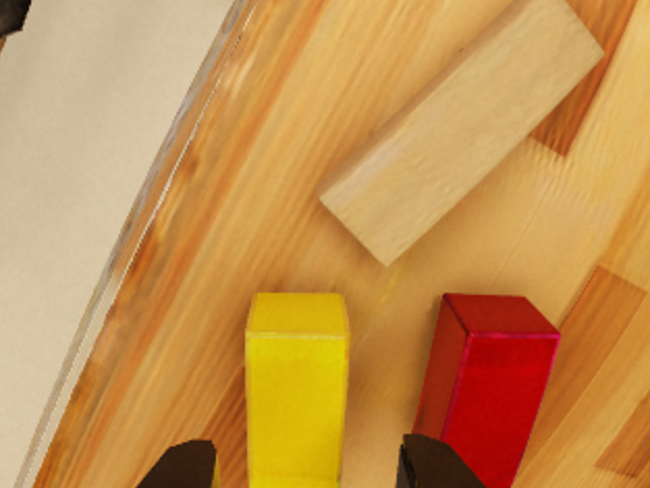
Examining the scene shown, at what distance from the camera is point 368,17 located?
157mm

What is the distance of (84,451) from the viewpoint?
0.199 meters

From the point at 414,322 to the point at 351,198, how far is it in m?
0.053

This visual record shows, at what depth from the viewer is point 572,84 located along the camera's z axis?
15.2cm

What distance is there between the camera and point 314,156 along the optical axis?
16.9 centimetres

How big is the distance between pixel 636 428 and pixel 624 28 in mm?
158

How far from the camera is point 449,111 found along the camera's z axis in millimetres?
152

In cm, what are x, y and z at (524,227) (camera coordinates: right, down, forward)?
(6.4, -0.4, 18.1)

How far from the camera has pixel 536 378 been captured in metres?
0.162

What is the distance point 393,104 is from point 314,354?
7.4 centimetres

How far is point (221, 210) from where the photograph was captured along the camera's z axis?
6.78 inches

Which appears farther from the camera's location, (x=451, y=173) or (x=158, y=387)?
(x=158, y=387)

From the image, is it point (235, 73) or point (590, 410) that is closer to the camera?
point (235, 73)

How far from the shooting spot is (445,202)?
160mm

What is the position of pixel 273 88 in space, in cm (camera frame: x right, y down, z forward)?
(-1.5, -4.4, 16.2)

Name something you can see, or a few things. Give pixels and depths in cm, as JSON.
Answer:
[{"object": "yellow block", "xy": [306, 466], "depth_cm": 16.7}, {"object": "red block", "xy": [474, 391], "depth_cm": 16.2}]

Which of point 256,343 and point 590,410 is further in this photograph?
point 590,410

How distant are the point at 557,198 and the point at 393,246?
0.060 meters
